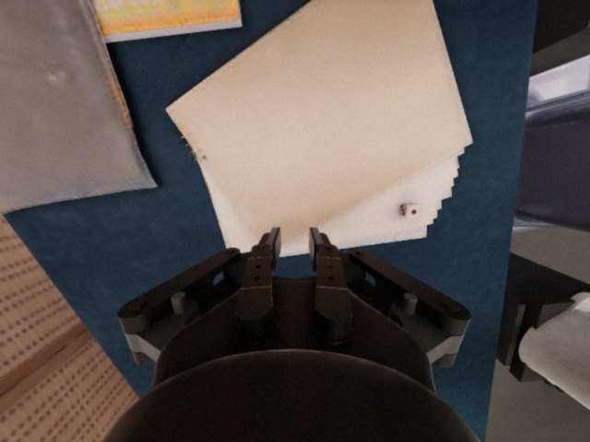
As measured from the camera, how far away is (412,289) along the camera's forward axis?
0.078 m

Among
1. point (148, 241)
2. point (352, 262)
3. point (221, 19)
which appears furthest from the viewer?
point (148, 241)

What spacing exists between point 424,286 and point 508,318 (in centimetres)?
41.5

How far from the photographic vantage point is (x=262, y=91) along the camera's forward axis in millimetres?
201

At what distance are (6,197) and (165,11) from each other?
31.3 centimetres

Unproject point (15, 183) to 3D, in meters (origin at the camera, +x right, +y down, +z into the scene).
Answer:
(-0.356, -0.047, 0.228)

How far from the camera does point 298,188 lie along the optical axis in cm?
23.2

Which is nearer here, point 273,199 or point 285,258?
point 273,199

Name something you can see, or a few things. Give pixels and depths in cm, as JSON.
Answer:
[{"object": "beige notebook", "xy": [263, 129], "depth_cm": 21.2}, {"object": "white die", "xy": [415, 211], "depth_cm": 22.4}]

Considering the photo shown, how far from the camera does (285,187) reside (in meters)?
0.231

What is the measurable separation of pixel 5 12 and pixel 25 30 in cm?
1.8

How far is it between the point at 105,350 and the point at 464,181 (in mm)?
646

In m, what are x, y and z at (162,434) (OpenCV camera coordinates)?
(-0.015, 0.025, 0.021)

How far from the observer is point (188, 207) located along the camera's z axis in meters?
0.248

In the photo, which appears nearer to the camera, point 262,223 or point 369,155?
point 369,155

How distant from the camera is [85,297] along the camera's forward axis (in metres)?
0.296

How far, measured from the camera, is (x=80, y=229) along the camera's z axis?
260 mm

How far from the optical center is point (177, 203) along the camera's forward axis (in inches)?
9.71
